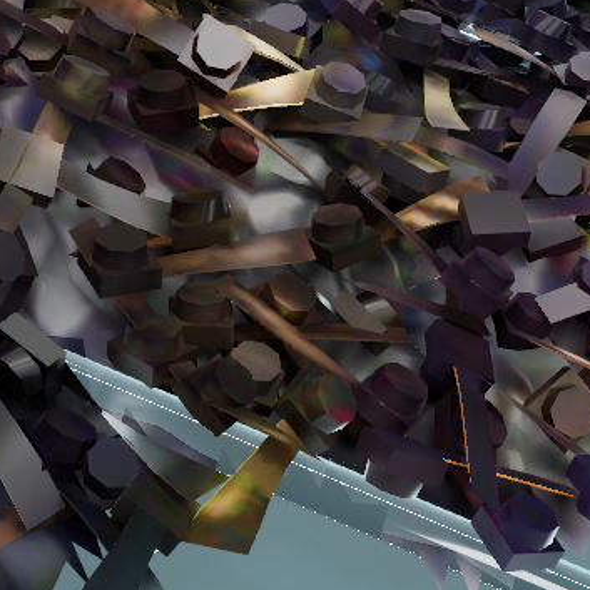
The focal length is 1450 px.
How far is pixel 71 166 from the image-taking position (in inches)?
6.70

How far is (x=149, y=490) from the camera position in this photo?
0.480ft

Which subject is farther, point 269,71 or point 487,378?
point 269,71

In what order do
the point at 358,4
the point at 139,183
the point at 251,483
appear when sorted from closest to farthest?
the point at 251,483, the point at 139,183, the point at 358,4

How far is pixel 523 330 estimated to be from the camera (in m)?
0.179

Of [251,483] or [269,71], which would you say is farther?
[269,71]

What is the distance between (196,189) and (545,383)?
48 mm

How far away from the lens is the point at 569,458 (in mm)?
173

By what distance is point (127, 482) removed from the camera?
0.148 metres

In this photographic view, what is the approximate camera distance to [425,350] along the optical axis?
179 mm

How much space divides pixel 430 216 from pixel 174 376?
0.138 feet

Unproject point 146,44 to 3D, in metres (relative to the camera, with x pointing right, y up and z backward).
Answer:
(-0.020, 0.034, -0.200)

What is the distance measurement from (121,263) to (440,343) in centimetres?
3.8

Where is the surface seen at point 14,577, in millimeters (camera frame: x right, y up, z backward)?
(-28, -28, -144)

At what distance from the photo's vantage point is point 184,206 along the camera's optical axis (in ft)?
0.562

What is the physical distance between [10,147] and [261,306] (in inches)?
1.34

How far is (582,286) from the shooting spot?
0.181m

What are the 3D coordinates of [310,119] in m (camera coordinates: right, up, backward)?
(0.002, 0.023, -0.190)

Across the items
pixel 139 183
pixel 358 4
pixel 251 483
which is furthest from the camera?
pixel 358 4

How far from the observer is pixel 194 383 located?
160 millimetres

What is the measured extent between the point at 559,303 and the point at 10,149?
69mm

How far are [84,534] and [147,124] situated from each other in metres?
0.056

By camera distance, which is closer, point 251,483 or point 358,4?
point 251,483
